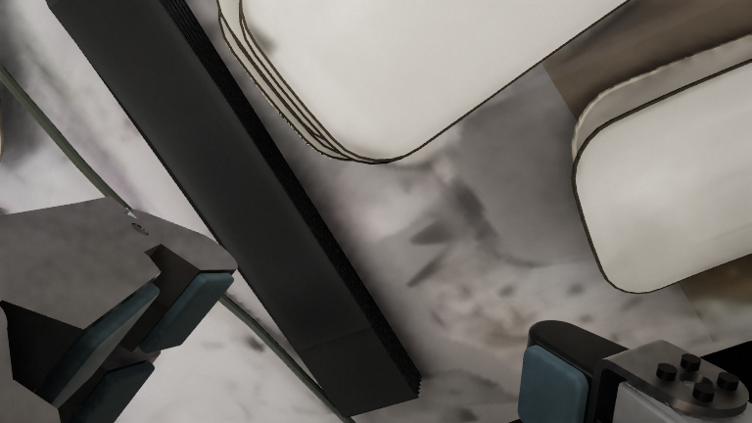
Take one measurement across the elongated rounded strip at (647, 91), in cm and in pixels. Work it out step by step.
Physical size ≈ 6.2 cm
Edges: (572, 135), (745, 35)
Size in the image = sqrt((745 - 572)^2 + (135 - 35)^2) = 200 px
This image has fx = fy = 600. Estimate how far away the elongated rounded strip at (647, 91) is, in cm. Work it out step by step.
Depth = focal length * physical size / size in the image = 600 * 6.2 / 200 = 18.6 cm
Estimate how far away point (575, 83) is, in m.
0.220
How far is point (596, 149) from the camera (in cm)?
20.2
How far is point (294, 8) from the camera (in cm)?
16.7
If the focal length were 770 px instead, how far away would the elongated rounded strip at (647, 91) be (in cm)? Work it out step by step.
Depth = focal length * physical size / size in the image = 770 * 6.2 / 200 = 23.9 cm
